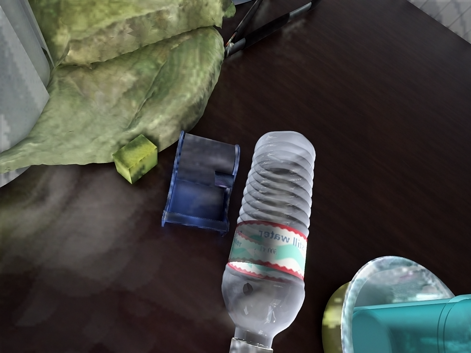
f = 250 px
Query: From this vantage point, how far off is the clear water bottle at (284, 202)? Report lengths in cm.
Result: 19.8
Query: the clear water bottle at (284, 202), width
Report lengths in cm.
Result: 5.9
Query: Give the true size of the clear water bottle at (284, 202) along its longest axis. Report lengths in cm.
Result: 17.3
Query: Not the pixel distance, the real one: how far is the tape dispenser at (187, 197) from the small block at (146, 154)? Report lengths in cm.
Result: 5.6
